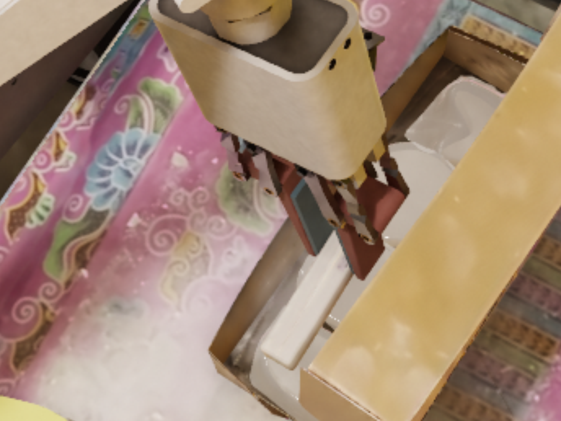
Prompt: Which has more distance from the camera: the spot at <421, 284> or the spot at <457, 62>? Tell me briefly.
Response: The spot at <457, 62>.

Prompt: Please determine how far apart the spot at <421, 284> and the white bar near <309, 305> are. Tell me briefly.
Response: Looks like 4.3 in.

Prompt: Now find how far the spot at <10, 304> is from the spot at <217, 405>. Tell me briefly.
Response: Straight line: 4.9 in.

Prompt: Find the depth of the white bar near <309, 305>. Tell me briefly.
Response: Somewhere near 36.3 in.

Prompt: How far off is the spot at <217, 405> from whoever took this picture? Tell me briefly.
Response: Estimated at 38.3 in.

